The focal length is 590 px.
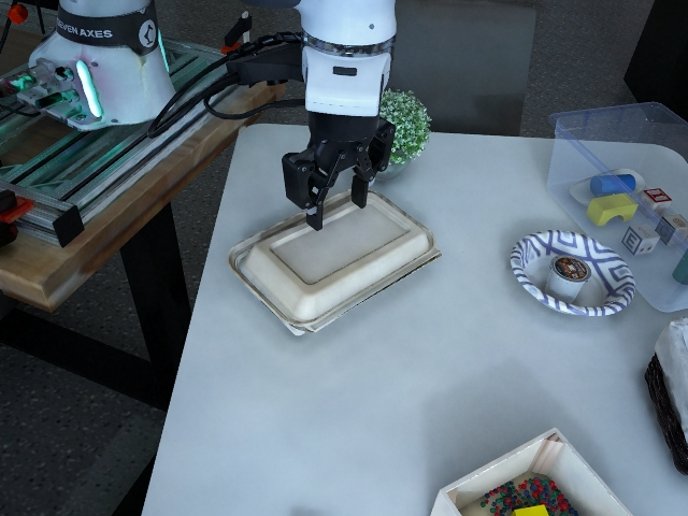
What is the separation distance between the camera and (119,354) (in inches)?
56.59

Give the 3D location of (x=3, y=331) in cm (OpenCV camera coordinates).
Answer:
(-84.2, 18.2, 147.0)

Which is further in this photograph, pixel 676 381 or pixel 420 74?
pixel 420 74

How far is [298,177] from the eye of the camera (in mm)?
595

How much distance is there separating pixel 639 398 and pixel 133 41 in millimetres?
736

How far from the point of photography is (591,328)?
71.7 cm

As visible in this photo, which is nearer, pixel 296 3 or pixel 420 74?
pixel 296 3

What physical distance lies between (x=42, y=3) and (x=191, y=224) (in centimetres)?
86.1

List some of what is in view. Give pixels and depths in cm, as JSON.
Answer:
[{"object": "beige takeout container", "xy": [330, 271], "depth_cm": 66.9}, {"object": "wooden box", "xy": [471, 489], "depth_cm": 52.0}, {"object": "white patterned bowl", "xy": [620, 289], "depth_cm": 72.9}, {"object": "coffee pod", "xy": [562, 278], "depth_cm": 70.8}]

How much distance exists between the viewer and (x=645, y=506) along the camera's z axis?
557 millimetres

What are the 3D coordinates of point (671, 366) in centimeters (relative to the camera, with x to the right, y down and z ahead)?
(32.8, 10.8, 59.5)

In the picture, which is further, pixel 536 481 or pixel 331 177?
pixel 331 177

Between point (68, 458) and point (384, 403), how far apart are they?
100.6cm

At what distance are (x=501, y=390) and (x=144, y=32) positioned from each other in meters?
0.620

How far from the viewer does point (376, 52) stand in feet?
1.726

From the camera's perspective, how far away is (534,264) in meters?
0.789

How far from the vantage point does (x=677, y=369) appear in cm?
58.1

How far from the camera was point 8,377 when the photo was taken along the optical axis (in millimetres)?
1468
